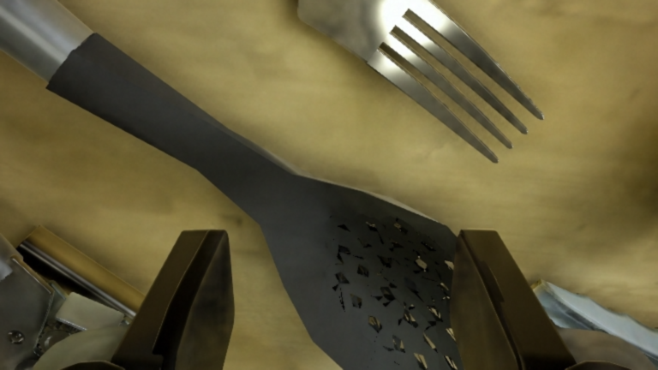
Distance (the slotted spoon at (260, 179), point (308, 302)) - 5.8 centimeters
the fork at (368, 21) minus point (4, 0) depth - 2.8 centimeters
point (58, 346) camera depth - 7.2 centimeters
camera range to the slotted spoon at (260, 179) - 16.8 centimeters
viewer distance to point (308, 302) - 19.9 centimeters
camera range to point (406, 223) - 19.0 centimeters
